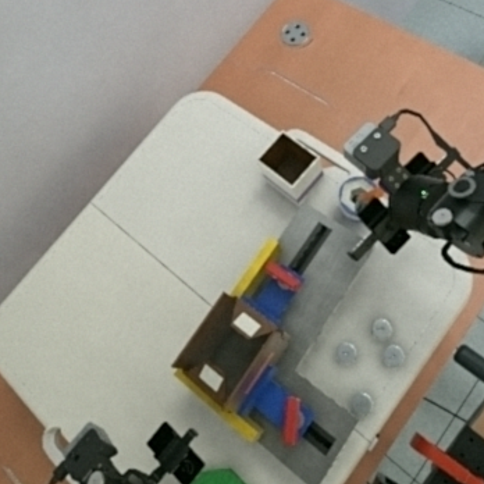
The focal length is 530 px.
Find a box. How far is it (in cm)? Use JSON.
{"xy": [241, 312], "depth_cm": 57.3}
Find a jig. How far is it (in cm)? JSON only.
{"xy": [294, 302], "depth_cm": 63.9}
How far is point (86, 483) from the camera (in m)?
0.429
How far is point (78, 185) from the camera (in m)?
1.003
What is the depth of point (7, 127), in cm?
79.9
